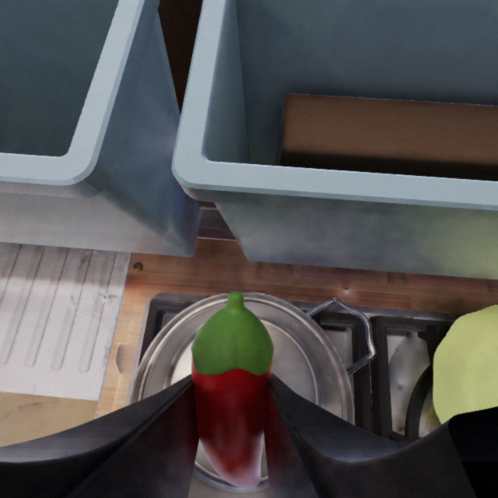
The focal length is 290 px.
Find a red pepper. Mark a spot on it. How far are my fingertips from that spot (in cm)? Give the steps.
Where the fingertips would meet: at (231, 378), depth ≈ 11.2 cm
Red pepper: at (248, 347), depth ≈ 8.3 cm
Forward = object depth − fingertip depth = 8.3 − 11.2 = -2.9 cm
Right of the fingertips ≈ 0.7 cm
Down from the fingertips ≈ -2.2 cm
Straight-line distance = √(forward² + right² + down²) = √((-2.9)² + 0.7² + (-2.2)²) = 3.7 cm
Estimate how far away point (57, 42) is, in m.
0.074
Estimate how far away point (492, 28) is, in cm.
6.3
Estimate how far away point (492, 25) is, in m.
0.063
